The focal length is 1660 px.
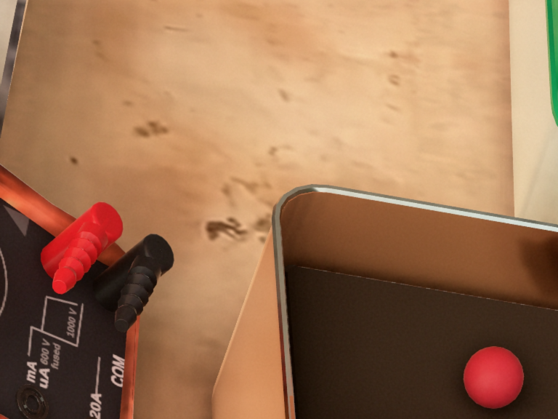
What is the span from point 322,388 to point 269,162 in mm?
146

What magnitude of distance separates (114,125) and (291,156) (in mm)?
60

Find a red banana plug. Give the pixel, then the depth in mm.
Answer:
(57, 259), 428 mm

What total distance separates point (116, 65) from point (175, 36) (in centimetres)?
2.8

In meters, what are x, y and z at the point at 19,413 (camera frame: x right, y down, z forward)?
(-0.062, 0.049, 0.400)

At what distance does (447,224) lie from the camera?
1.463ft

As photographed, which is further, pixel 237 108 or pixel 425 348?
pixel 237 108

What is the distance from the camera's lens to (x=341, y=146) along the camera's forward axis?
0.57 metres

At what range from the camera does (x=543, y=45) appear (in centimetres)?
54.5

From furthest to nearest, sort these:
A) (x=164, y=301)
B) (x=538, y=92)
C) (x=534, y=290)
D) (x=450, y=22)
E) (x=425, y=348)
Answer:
(x=450, y=22)
(x=538, y=92)
(x=164, y=301)
(x=534, y=290)
(x=425, y=348)

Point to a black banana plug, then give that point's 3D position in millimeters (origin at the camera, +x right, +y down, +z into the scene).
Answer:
(111, 292), at (-44, 22, 439)

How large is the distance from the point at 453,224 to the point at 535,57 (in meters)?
0.13

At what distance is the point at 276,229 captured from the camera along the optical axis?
16.61 inches

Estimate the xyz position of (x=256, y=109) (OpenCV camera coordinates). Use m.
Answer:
(-0.008, -0.034, 0.568)

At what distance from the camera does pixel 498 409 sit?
43.0 centimetres

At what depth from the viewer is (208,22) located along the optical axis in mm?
591

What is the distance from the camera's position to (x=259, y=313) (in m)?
0.43

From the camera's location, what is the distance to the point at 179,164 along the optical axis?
54.1cm

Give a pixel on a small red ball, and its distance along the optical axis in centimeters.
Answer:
[491, 368], 42.0 centimeters

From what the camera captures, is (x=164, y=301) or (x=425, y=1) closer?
(x=164, y=301)
